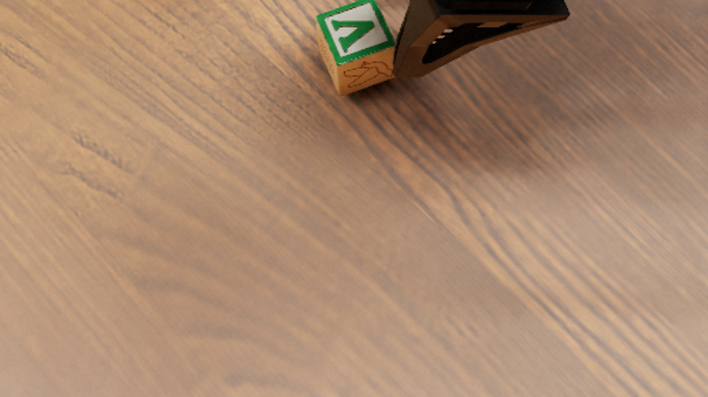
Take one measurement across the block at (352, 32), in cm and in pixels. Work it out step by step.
Physical size ≈ 4.0 cm
Edges: (342, 5), (371, 84)
Size in pixels = √((371 - 342)² + (84 - 5)²) = 84 px
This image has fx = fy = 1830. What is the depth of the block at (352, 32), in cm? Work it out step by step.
Depth = focal length × physical size / size in pixels = 1830 × 4.0 / 84 = 87.1 cm
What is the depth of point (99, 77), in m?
0.874
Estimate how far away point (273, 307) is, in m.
0.810
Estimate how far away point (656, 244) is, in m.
0.811
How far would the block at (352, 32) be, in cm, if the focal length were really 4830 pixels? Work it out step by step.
Depth = focal length × physical size / size in pixels = 4830 × 4.0 / 84 = 230.0 cm
